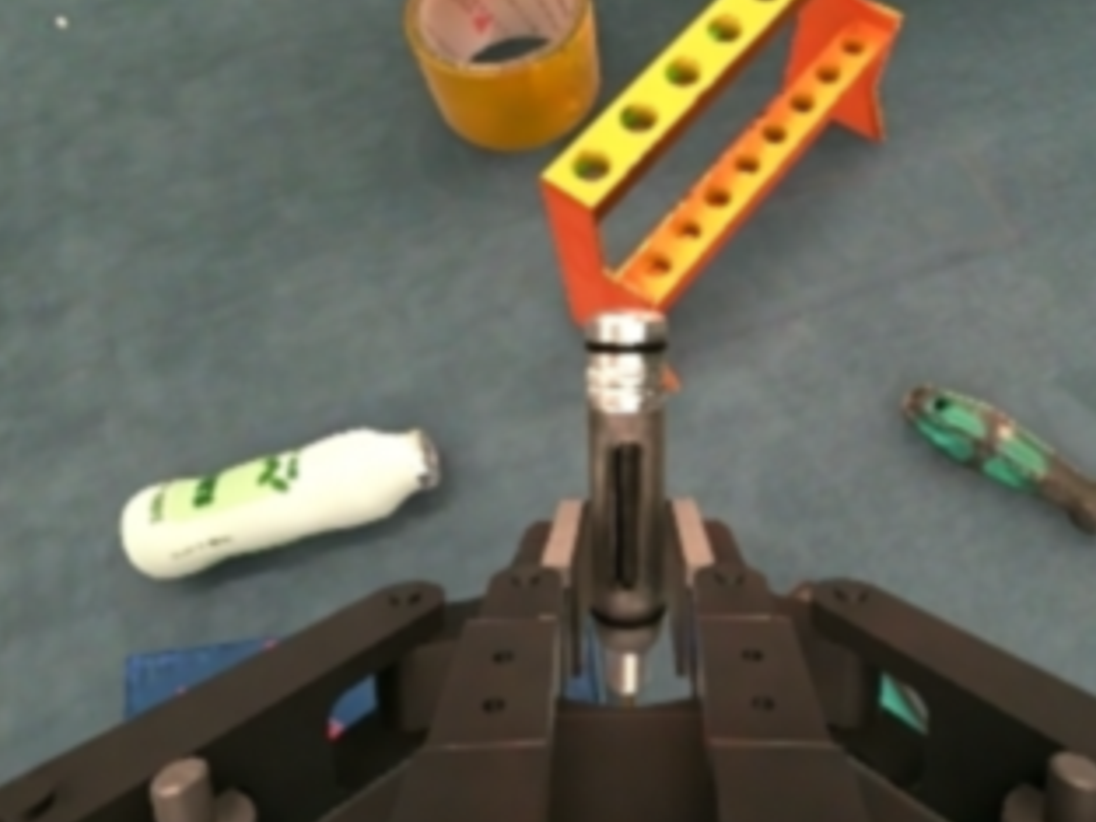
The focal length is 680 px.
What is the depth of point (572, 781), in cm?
7.0
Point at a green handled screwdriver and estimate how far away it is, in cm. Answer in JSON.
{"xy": [992, 438], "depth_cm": 26.3}
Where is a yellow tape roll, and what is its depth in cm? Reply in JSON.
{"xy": [460, 19], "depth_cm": 35.9}
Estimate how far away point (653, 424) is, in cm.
14.4
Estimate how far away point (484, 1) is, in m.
0.360
